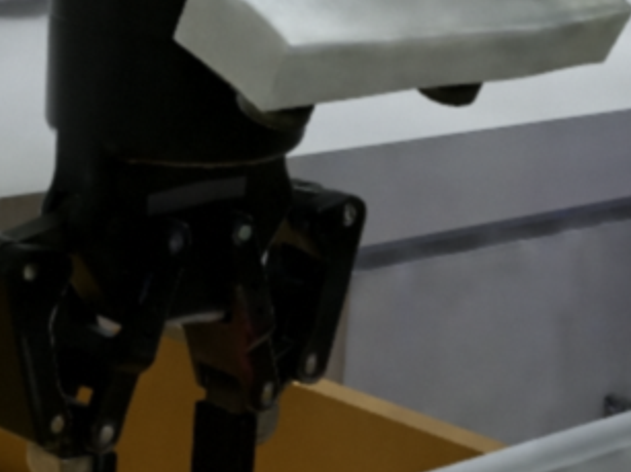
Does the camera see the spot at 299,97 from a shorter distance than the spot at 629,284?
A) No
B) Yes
B) Yes
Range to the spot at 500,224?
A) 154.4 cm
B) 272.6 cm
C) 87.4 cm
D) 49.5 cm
C) 87.4 cm
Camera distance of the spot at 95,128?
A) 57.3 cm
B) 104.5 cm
A) 57.3 cm
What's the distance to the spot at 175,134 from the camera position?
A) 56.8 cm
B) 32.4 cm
A) 56.8 cm
